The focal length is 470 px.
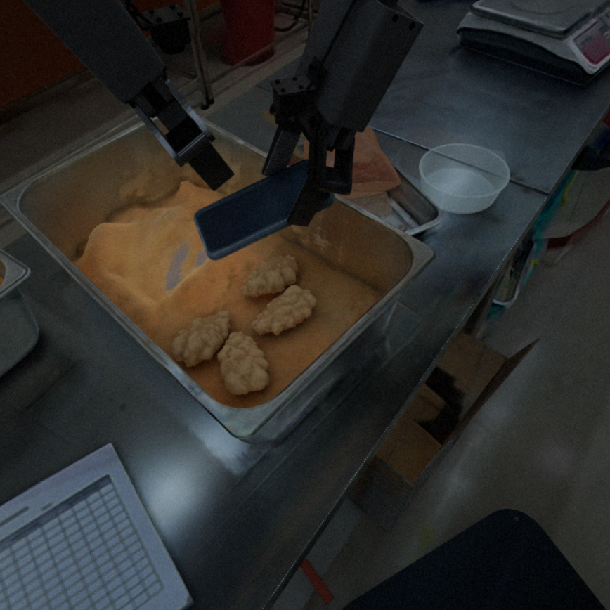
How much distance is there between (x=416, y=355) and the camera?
0.653 m

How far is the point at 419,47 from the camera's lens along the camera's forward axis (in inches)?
47.55

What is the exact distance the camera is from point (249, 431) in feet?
1.428

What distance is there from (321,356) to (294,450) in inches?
6.19

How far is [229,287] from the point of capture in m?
0.707

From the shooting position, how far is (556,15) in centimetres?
105.8

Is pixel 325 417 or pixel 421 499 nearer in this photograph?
pixel 325 417

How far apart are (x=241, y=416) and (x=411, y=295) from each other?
37.0cm

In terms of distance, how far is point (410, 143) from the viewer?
0.959m

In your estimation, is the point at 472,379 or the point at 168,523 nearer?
the point at 168,523

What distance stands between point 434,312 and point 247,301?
0.898 ft

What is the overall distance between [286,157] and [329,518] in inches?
16.14

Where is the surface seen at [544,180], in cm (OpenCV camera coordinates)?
(43.6, -22.7, 87.2)

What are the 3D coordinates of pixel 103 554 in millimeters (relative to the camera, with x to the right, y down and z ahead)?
(-215, 266, 502)

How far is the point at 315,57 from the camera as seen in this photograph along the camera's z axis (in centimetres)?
41.1

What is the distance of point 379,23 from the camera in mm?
347

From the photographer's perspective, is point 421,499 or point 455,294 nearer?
point 455,294

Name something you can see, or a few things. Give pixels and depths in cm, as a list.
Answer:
- dark blue phone [223,226]: 49.5 cm
- weighing platter [553,5]: 109.1 cm
- large steel pan [388,253]: 61.6 cm
- clear shallow plastic bowl [466,180]: 87.4 cm
